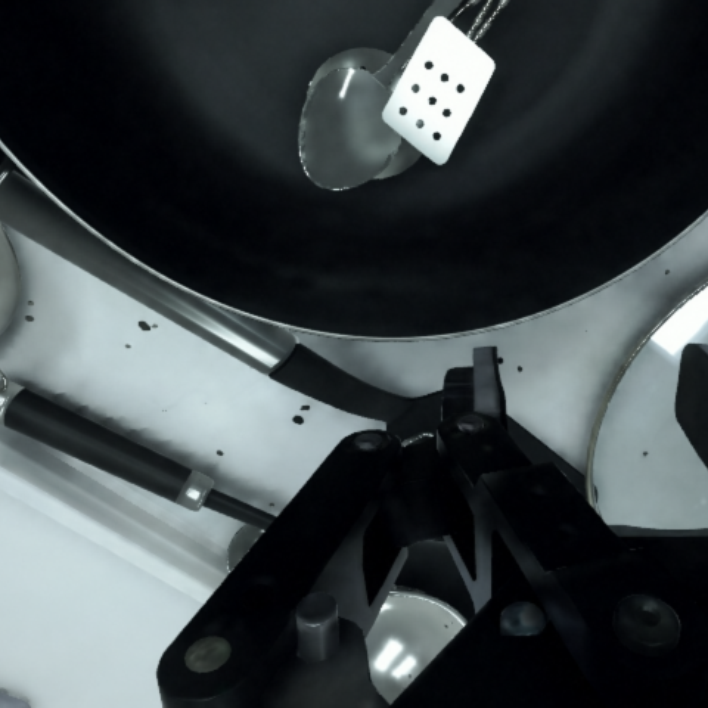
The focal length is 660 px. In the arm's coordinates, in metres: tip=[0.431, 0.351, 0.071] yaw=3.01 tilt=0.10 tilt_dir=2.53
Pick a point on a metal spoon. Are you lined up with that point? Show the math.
Metal spoon: pixel (360, 140)
Spot straight below the gripper: (502, 229)
Offset right in the picture ≈ -0.060 m
Offset up in the picture ≈ 0.042 m
Picture right, in the arm's axes = (cos(yaw), sin(yaw)) = (cos(3.01), sin(3.01)) = (-0.991, 0.131)
Picture up, in the arm's axes = (-sin(yaw), cos(yaw)) = (-0.131, -0.991)
Move = offset right * picture right + offset up * picture up = -0.060 * (-0.991, 0.131) + 0.042 * (-0.131, -0.991) = (0.054, -0.049) m
New position = tip + move = (0.431, 0.351) + (0.054, -0.049) = (0.485, 0.302) m
Length of the move = sqrt(0.054^2 + (-0.049)^2) = 0.073 m
Lined up (within 0.02 m)? 0.073 >= 0.02, so no
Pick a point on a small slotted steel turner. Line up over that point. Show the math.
Small slotted steel turner: pixel (437, 47)
Spot straight below the gripper: (502, 229)
Offset right in the picture ≈ -0.028 m
Offset up in the picture ≈ 0.076 m
Picture right, in the arm's axes = (cos(yaw), sin(yaw)) = (cos(3.01), sin(3.01)) = (-0.991, 0.131)
Picture up, in the arm's axes = (-sin(yaw), cos(yaw)) = (-0.131, -0.991)
Move = offset right * picture right + offset up * picture up = -0.028 * (-0.991, 0.131) + 0.076 * (-0.131, -0.991) = (0.018, -0.079) m
New position = tip + move = (0.431, 0.351) + (0.018, -0.079) = (0.449, 0.272) m
Length of the move = sqrt(0.018^2 + (-0.079)^2) = 0.081 m
Lined up before the move (within 0.02 m)? 0.081 >= 0.02, so no
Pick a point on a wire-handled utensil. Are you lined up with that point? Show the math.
Wire-handled utensil: pixel (375, 62)
Spot straight below the gripper: (502, 229)
Offset right in the picture ≈ -0.053 m
Offset up in the picture ≈ 0.071 m
Picture right, in the arm's axes = (cos(yaw), sin(yaw)) = (cos(3.01), sin(3.01)) = (-0.991, 0.131)
Picture up, in the arm's axes = (-sin(yaw), cos(yaw)) = (-0.131, -0.991)
Move = offset right * picture right + offset up * picture up = -0.053 * (-0.991, 0.131) + 0.071 * (-0.131, -0.991) = (0.043, -0.077) m
New position = tip + move = (0.431, 0.351) + (0.043, -0.077) = (0.474, 0.274) m
Length of the move = sqrt(0.043^2 + (-0.077)^2) = 0.088 m
Lined up (within 0.02 m)? 0.088 >= 0.02, so no
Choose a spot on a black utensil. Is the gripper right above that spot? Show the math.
Black utensil: pixel (102, 450)
Spot straight below the gripper: (502, 229)
Offset right in the picture ≈ -0.189 m
Offset up in the picture ≈ -0.091 m
Picture right, in the arm's axes = (cos(yaw), sin(yaw)) = (cos(3.01), sin(3.01)) = (-0.991, 0.131)
Picture up, in the arm's axes = (-sin(yaw), cos(yaw)) = (-0.131, -0.991)
Move = offset right * picture right + offset up * picture up = -0.189 * (-0.991, 0.131) + (-0.091) * (-0.131, -0.991) = (0.199, 0.065) m
New position = tip + move = (0.431, 0.351) + (0.199, 0.065) = (0.630, 0.416) m
Length of the move = sqrt(0.199^2 + 0.065^2) = 0.209 m
Lined up (within 0.02 m)? 0.209 >= 0.02, so no
